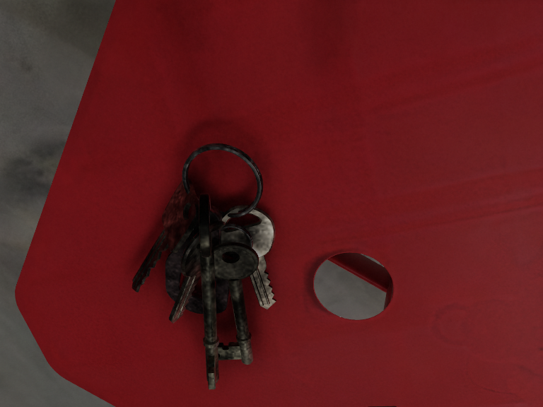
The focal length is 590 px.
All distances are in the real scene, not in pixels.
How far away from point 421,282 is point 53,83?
625 millimetres

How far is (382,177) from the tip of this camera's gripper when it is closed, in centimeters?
11.8

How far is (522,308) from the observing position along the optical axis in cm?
24.0

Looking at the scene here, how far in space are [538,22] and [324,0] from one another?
0.233 feet

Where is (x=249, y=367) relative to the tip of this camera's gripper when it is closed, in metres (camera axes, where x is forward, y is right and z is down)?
(0.141, -0.015, 0.018)

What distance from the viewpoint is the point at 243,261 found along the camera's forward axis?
0.790ft

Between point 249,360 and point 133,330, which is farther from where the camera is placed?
point 133,330

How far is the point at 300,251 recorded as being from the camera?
0.250 meters

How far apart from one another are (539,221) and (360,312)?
1.905 ft

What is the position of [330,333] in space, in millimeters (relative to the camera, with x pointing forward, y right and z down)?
(265, 26, 58)

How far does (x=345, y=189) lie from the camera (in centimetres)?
23.4

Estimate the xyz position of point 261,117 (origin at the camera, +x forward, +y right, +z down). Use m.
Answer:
(0.229, -0.004, -0.033)

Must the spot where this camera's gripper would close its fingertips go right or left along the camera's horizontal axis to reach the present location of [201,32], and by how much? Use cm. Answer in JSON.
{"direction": "left", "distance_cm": 3.1}

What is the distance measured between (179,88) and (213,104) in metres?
0.014

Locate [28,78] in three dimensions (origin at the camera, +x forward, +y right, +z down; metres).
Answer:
(0.744, -0.304, -0.157)

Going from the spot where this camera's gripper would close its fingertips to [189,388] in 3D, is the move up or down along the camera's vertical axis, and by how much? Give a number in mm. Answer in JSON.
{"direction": "down", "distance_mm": 32}

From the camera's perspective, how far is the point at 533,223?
0.734 ft

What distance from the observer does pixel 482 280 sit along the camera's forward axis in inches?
9.37

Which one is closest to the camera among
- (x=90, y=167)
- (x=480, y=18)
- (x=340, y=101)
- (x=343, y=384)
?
(x=480, y=18)

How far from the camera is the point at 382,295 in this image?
76.9cm

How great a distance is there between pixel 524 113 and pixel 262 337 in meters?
0.147

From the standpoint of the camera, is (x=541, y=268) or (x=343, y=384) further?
(x=343, y=384)

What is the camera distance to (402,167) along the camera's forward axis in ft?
0.740

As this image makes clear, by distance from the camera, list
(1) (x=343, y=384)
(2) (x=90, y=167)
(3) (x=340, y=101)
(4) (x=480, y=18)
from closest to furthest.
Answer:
(4) (x=480, y=18), (3) (x=340, y=101), (2) (x=90, y=167), (1) (x=343, y=384)

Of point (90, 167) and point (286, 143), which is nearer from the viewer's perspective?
point (286, 143)

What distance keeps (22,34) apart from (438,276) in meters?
0.649

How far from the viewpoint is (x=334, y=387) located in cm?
27.7
